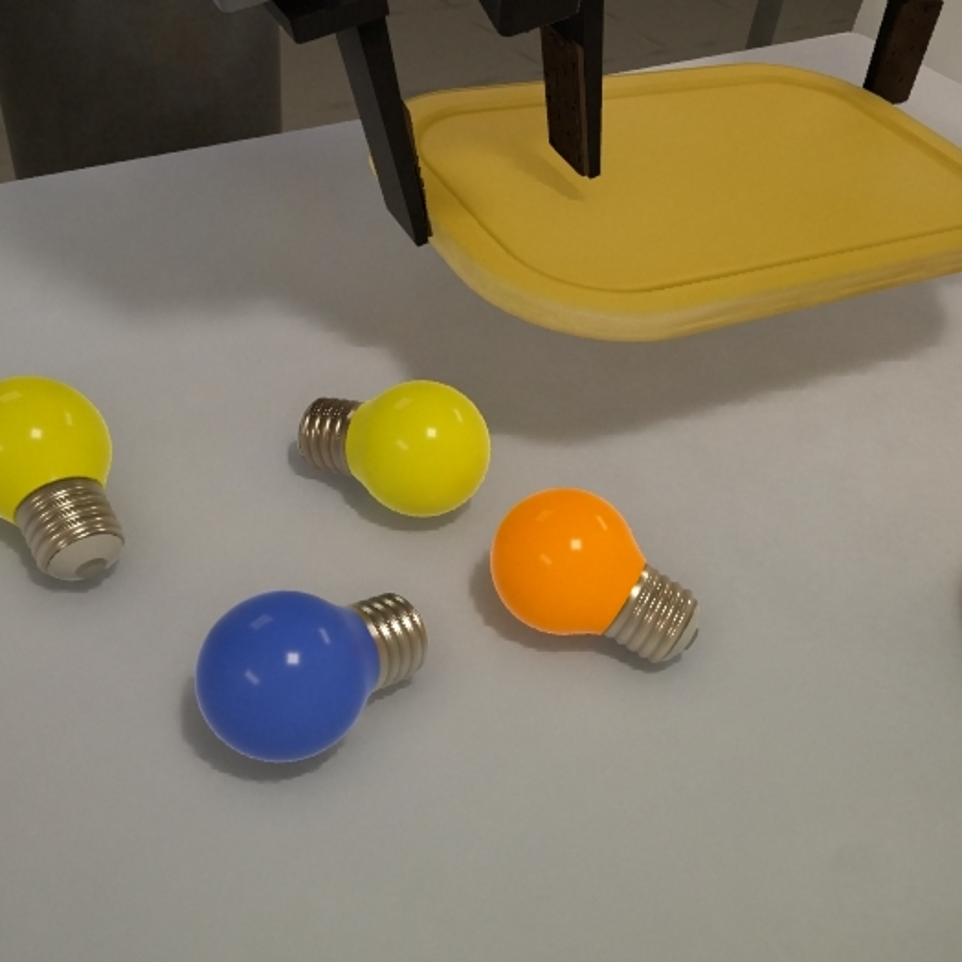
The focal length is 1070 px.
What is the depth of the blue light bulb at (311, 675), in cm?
26.6
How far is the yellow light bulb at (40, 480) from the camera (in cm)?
30.0
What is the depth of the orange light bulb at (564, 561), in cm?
31.4
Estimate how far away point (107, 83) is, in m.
0.552
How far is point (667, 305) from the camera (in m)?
0.333
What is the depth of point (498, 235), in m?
0.352
